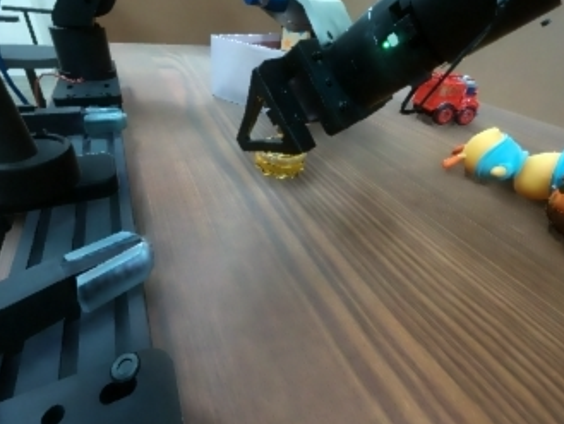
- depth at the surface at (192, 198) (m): 0.229
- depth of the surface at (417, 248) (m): 0.224
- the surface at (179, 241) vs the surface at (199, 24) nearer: surface at (179, 241)
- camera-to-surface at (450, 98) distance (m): 0.442
